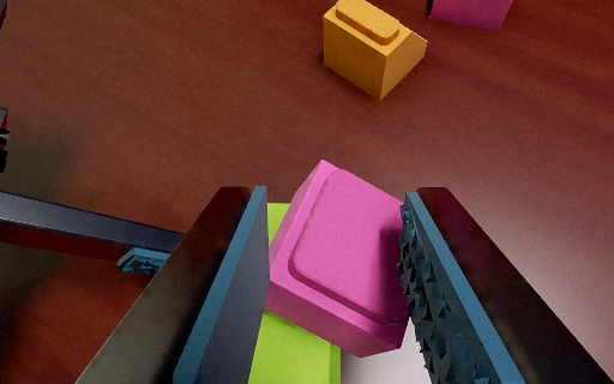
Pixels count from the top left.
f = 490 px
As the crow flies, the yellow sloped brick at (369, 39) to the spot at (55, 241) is 12.8 centimetres.
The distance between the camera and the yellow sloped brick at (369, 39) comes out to 18.5 centimetres.
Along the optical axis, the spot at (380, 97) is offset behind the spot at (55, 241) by 7.3 centimetres.
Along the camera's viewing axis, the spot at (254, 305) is 7.5 centimetres out.
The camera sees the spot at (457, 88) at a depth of 20.8 centimetres.
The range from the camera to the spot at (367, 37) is 18.5 centimetres.
